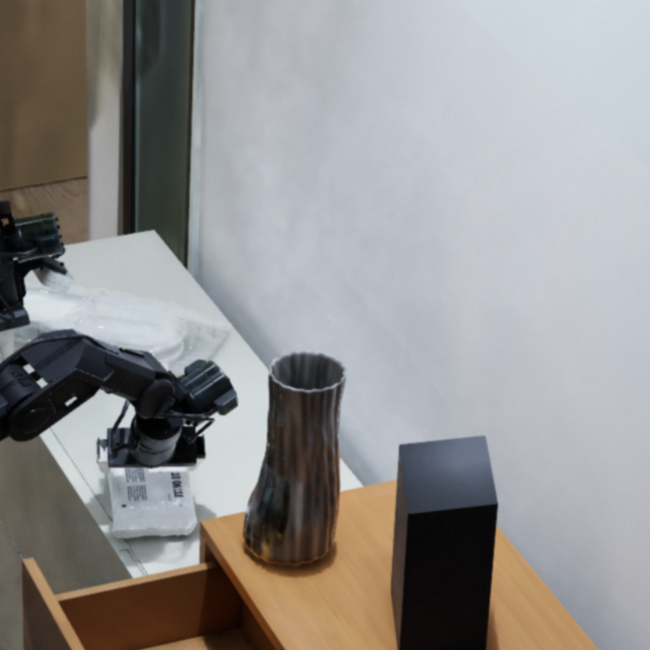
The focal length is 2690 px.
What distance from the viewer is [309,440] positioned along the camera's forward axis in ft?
9.548

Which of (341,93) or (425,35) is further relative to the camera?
(341,93)

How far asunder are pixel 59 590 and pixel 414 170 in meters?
0.781

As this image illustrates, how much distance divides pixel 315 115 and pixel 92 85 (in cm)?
86.0

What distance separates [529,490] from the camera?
3.049 metres

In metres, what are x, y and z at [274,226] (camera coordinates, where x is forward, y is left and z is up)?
(3.619, 0.068, 0.133)

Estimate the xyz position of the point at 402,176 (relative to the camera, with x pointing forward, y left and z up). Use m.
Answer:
(3.212, -0.093, 0.177)

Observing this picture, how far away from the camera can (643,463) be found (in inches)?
109.88

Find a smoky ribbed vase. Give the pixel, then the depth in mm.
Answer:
[301,433], 2906 mm

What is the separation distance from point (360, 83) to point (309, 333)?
0.430 m

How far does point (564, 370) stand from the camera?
291.6cm

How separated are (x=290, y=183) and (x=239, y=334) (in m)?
0.350

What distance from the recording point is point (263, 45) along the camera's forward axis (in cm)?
354.1

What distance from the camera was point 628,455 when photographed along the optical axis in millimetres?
2818

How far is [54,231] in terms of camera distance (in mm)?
3474

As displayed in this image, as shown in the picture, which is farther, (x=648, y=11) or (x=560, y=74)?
(x=560, y=74)

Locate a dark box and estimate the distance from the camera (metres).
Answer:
[435,481], 2.815 metres

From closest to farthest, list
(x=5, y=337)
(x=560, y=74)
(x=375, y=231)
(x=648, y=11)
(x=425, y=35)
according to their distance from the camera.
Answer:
1. (x=648, y=11)
2. (x=560, y=74)
3. (x=425, y=35)
4. (x=375, y=231)
5. (x=5, y=337)

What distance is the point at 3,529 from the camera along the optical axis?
3.737m
